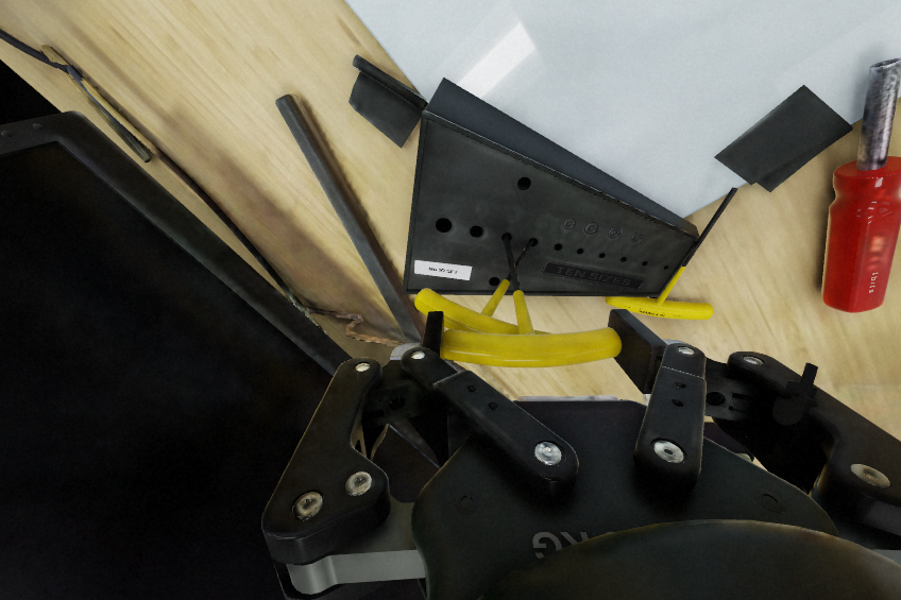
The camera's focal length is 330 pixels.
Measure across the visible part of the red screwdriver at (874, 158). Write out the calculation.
True size ≈ 14.9 cm
Endpoints: (848, 311), (891, 59)
Size in pixels = √((891 - 848)² + (311 - 59)²) = 256 px
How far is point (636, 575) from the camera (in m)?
0.035
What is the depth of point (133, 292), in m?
0.195
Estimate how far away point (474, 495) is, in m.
0.069
